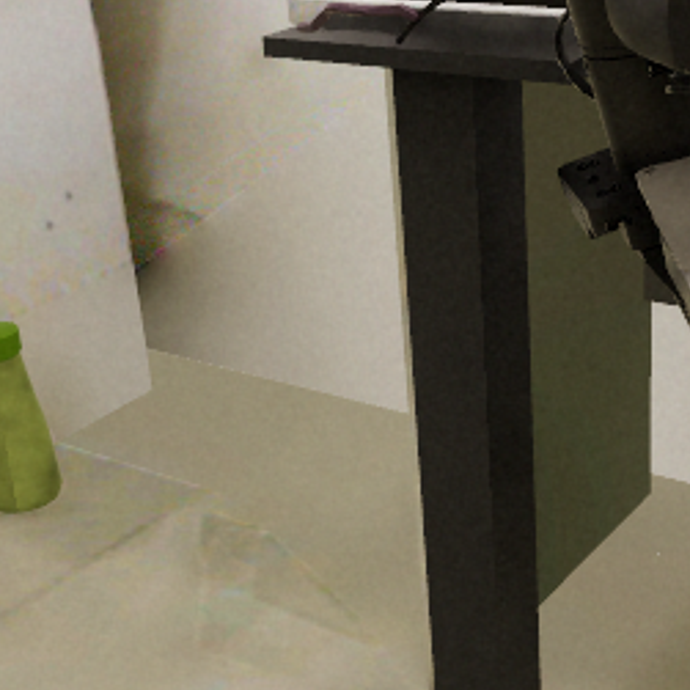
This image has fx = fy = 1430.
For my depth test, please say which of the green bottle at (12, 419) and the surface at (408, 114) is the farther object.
The green bottle at (12, 419).
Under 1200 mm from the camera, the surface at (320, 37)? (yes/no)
Yes.
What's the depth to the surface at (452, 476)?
About 936 mm.
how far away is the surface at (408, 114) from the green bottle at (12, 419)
About 1104 mm.
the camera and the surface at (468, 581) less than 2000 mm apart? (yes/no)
Yes.
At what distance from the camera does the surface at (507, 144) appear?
About 858 mm.
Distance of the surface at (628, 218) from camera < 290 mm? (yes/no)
No.
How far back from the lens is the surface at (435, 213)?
About 864 mm.
